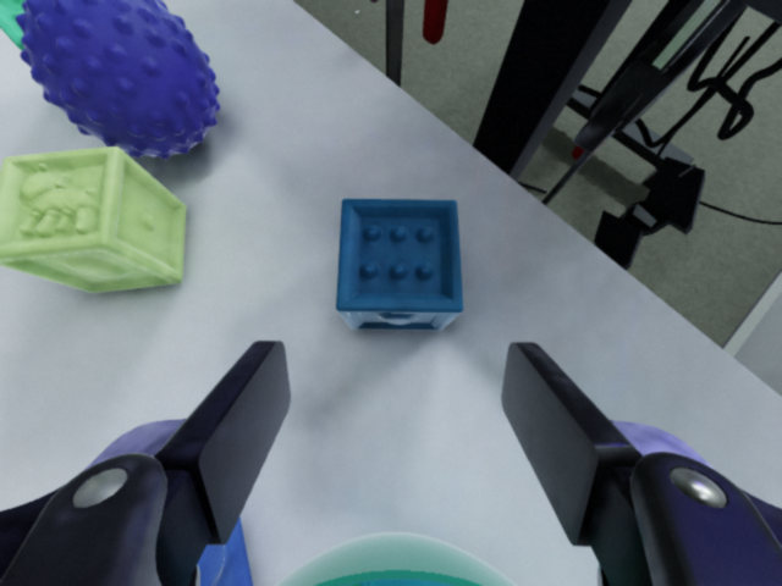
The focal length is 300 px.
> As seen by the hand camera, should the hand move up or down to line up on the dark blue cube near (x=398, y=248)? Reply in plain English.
Camera frame says up.
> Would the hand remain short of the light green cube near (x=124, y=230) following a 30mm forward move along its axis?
yep
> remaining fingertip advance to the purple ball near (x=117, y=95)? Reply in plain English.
Around 96mm forward.
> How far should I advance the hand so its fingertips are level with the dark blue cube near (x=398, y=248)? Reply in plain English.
59mm in the pointing direction.
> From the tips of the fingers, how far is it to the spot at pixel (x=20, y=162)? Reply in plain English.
It's 206mm.
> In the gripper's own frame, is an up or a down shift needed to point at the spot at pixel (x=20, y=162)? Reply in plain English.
Go up.
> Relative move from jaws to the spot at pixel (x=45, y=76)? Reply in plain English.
That's 166mm left, 97mm up and 94mm forward.
